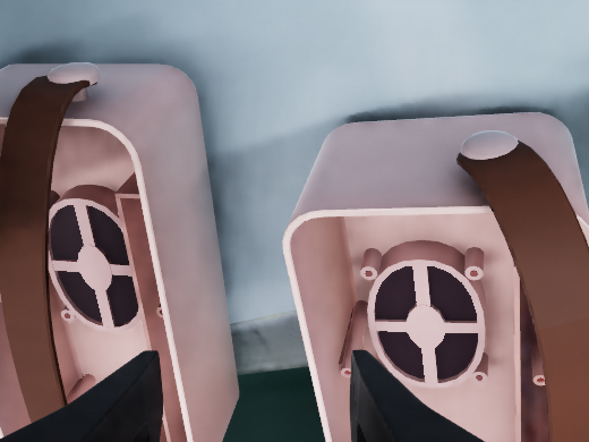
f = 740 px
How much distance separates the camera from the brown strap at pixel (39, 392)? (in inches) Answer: 9.4 inches.
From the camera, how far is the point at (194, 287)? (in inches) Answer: Roughly 10.8 inches from the viewpoint.
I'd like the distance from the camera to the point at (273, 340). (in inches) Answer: Around 13.1 inches.
